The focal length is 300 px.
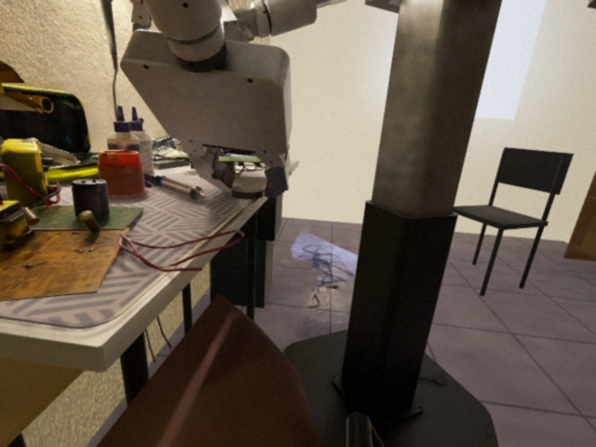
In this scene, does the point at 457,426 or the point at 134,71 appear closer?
the point at 134,71

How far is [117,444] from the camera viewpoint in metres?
0.232

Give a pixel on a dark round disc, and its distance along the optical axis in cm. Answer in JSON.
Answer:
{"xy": [253, 194], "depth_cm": 50.6}

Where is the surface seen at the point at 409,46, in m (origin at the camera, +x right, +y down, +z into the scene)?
(0.197, -0.315, 0.531)

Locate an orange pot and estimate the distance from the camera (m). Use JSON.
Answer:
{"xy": [125, 164], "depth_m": 0.459}

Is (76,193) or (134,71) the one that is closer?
(134,71)

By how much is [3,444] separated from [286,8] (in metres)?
0.928

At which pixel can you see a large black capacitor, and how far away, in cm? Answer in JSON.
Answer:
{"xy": [85, 190], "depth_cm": 33.0}

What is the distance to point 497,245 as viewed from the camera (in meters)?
1.749

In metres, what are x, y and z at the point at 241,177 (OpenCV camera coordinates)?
(-0.132, -0.108, 0.702)

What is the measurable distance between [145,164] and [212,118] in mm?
340

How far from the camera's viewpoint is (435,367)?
0.912m

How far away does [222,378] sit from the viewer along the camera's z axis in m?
0.321

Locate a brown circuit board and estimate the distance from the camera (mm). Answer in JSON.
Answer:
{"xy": [82, 254], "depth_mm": 264}

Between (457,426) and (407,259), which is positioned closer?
(407,259)

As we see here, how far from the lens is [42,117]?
639 mm

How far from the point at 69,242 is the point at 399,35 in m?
0.605

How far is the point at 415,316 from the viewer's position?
0.649 meters

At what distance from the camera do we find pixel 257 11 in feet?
2.526

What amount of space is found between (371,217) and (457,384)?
59.6cm

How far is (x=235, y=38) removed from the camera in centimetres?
74.5
